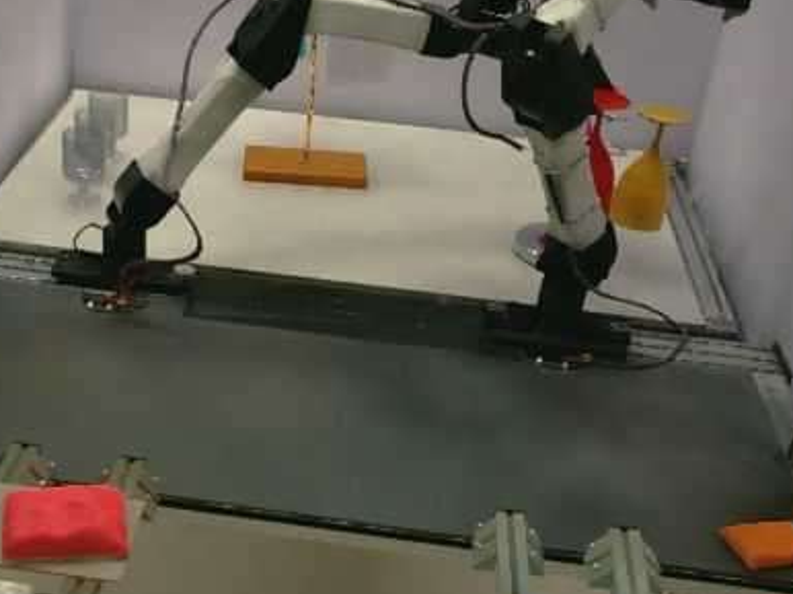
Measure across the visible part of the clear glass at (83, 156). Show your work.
Physical span ≈ 12.9 cm
Edge pixels: (83, 125), (83, 207)
Span in pixels = 207 - 125 = 82 px
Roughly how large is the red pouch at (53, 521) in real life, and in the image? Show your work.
Physical span ≈ 12.1 cm
Edge pixels: (2, 524), (124, 519)
Span in pixels = √((124 - 2)² + (524 - 519)²) = 122 px
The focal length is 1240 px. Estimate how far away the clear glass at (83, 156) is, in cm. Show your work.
Distance = focal length · physical span / span in pixels = 1240 · 12.9 / 82 = 195.1 cm
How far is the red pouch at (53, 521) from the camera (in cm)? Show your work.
Distance = focal length · physical span / span in pixels = 1240 · 12.1 / 122 = 123.0 cm
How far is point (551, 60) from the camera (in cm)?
140.8
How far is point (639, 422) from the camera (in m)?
1.540
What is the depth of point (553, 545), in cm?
132.1
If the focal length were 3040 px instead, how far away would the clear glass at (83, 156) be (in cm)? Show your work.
Distance = focal length · physical span / span in pixels = 3040 · 12.9 / 82 = 478.2 cm
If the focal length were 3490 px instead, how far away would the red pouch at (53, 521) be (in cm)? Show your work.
Distance = focal length · physical span / span in pixels = 3490 · 12.1 / 122 = 346.1 cm
